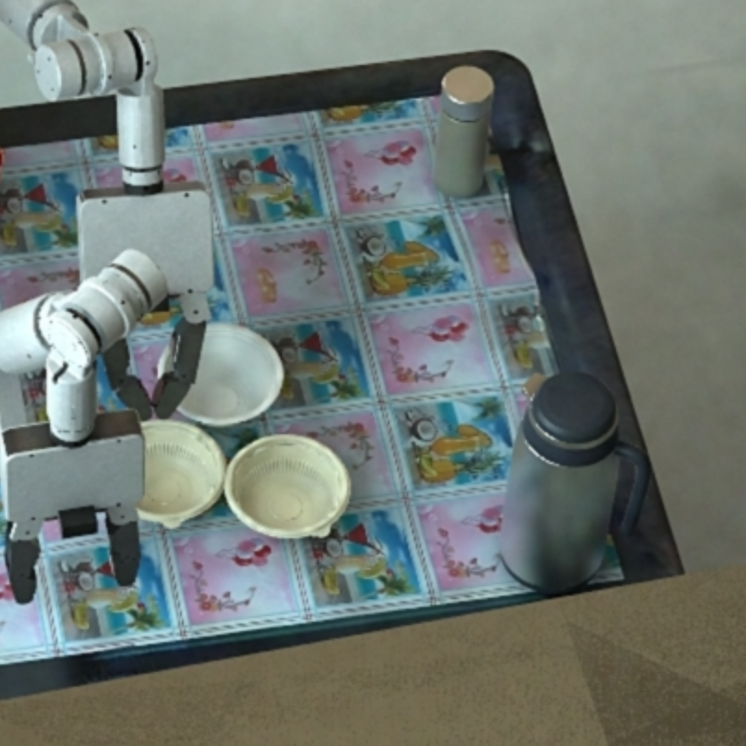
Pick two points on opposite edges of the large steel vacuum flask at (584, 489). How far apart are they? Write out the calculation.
Physical size ≈ 15.8 cm
Edges: (508, 478), (645, 499)
Size in pixels = √((645 − 508)² + (499 − 478)²) = 139 px
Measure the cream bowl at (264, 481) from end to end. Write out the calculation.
Physical size ≈ 14.9 cm
Edges: (224, 486), (350, 486)
Size in pixels = 350 − 224 = 126 px
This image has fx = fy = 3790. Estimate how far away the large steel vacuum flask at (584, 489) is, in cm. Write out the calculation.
Depth = focal length × physical size / size in pixels = 3790 × 15.8 / 139 = 430.8 cm
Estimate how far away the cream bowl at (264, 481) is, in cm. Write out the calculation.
Depth = focal length × physical size / size in pixels = 3790 × 14.9 / 126 = 448.2 cm
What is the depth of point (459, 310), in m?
4.729
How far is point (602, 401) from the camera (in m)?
4.263
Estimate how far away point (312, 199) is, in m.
4.840
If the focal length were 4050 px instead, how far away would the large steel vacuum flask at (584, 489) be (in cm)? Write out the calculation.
Depth = focal length × physical size / size in pixels = 4050 × 15.8 / 139 = 460.4 cm
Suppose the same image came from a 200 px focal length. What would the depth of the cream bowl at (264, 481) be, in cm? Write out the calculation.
Depth = focal length × physical size / size in pixels = 200 × 14.9 / 126 = 23.7 cm
